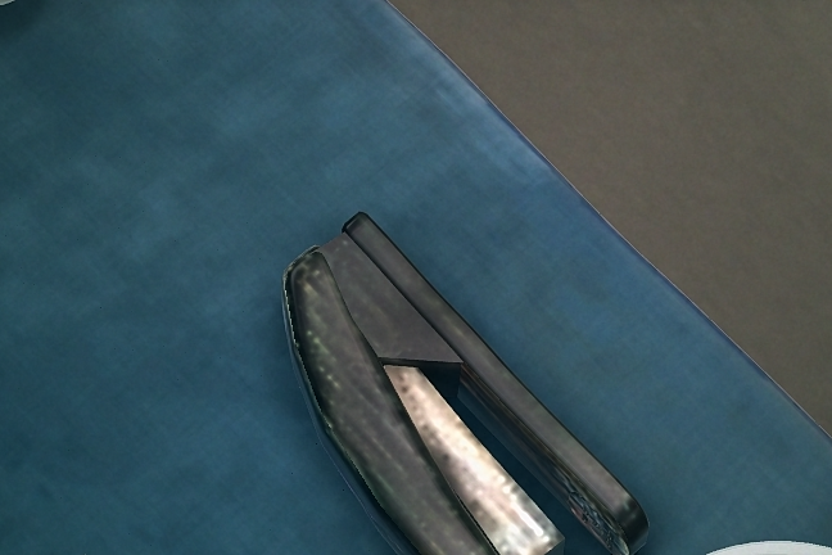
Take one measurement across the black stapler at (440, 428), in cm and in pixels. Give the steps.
Real span ≈ 5.5 cm
Edge pixels: (361, 504), (507, 366)
Span in the image = √((507 − 361)² + (504 − 366)²) = 201 px
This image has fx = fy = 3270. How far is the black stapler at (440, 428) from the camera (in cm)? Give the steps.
Depth = focal length × real span / span in the image = 3270 × 5.5 / 201 = 89.5 cm
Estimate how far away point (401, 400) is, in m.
0.894
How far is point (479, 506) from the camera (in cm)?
88.5
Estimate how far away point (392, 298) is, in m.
0.902
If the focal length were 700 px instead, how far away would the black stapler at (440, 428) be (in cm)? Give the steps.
Depth = focal length × real span / span in the image = 700 × 5.5 / 201 = 19.2 cm
